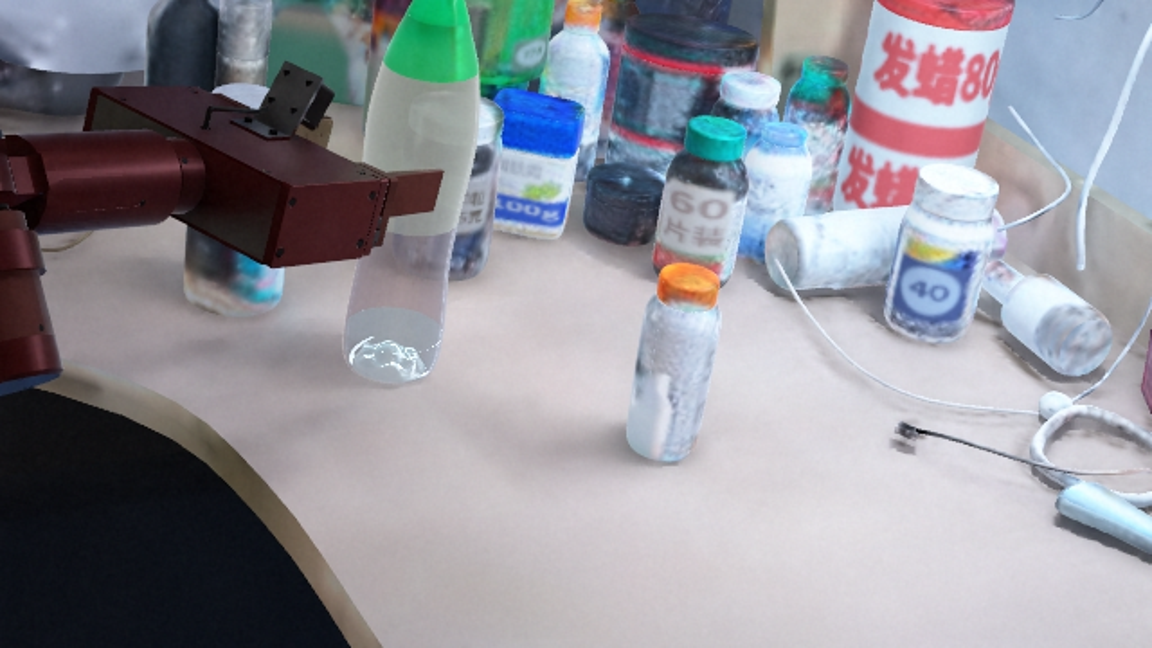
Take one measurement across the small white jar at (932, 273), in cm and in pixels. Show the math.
Actual size: about 5.8 cm
Edge pixels: (893, 263), (980, 286)
Size in pixels = sqrt((980 - 893)^2 + (286 - 263)^2) = 90 px
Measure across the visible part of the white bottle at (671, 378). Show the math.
Actual size: about 4.2 cm
Edge pixels: (633, 372), (708, 385)
Size in pixels = sqrt((708 - 633)^2 + (385 - 372)^2) = 76 px
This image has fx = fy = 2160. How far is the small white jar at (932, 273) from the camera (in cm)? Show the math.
Depth = focal length * actual size / size in pixels = 2160 * 5.8 / 90 = 139.2 cm
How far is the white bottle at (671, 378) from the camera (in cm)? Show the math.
Depth = focal length * actual size / size in pixels = 2160 * 4.2 / 76 = 119.4 cm
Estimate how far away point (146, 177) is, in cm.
101.4
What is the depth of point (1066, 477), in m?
1.246
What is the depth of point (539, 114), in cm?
142.7
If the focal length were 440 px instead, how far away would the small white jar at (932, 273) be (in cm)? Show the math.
Depth = focal length * actual size / size in pixels = 440 * 5.8 / 90 = 28.4 cm
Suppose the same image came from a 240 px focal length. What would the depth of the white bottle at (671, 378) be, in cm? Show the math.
Depth = focal length * actual size / size in pixels = 240 * 4.2 / 76 = 13.3 cm
